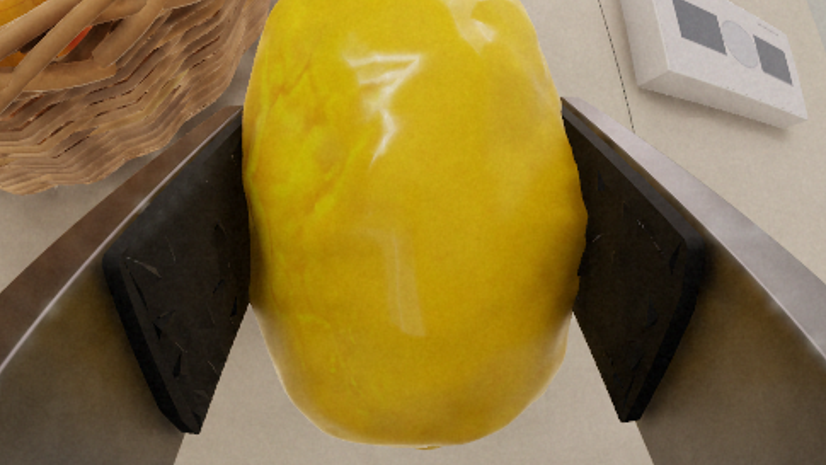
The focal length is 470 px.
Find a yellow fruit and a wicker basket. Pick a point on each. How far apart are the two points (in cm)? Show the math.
Yellow fruit: pixel (363, 143), depth: about 5.0 cm
Wicker basket: pixel (145, 94), depth: about 10.3 cm
Gap across the image: about 6.6 cm
Depth gap = 10.3 - 5.0 = 5.3 cm
Total distance = sqrt(gap across the image^2 + depth gap^2) = sqrt(6.6^2 + 5.3^2) = 8.5 cm
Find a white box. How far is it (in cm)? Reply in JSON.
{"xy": [692, 65], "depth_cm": 23.6}
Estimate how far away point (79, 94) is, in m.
0.083
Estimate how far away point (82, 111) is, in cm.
9.1
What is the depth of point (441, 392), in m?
0.050
